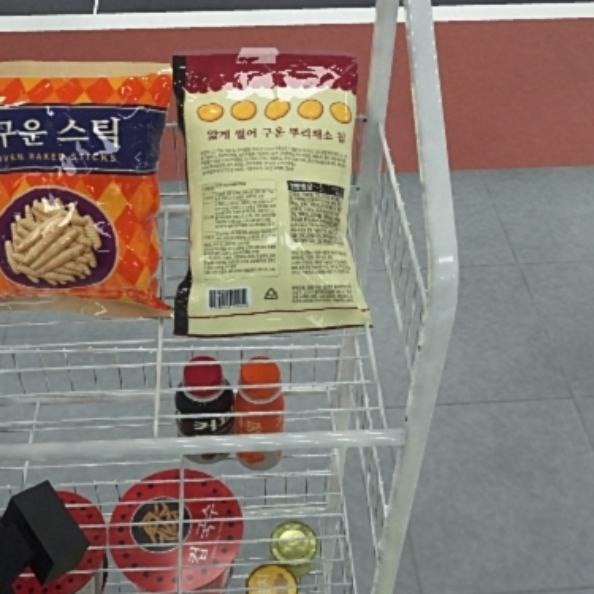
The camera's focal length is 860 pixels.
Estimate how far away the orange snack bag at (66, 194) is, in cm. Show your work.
Physical span ≈ 20.0 cm
Edge pixels: (65, 61), (67, 311)
Span in pixels = √((67 - 65)² + (311 - 61)²) = 250 px
Distance from the camera = focal length × physical span / span in pixels = 860 × 20.0 / 250 = 68.8 cm
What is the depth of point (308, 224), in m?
0.664
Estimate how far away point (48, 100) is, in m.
0.651
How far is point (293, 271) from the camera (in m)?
0.660
